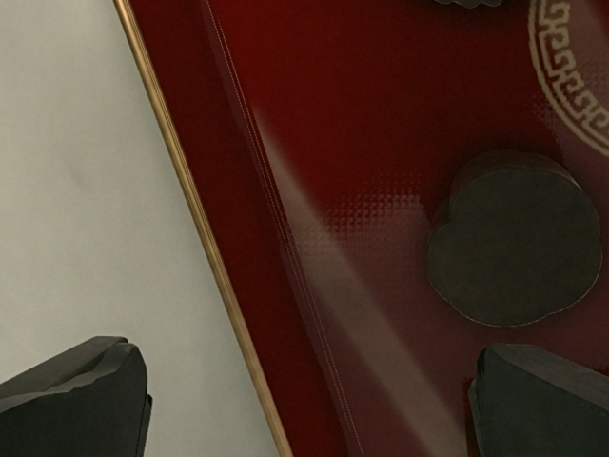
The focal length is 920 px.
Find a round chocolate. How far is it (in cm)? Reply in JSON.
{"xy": [529, 250], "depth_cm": 14.8}
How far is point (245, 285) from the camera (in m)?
0.15
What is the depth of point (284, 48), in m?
0.15
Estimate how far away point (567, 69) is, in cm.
15.1
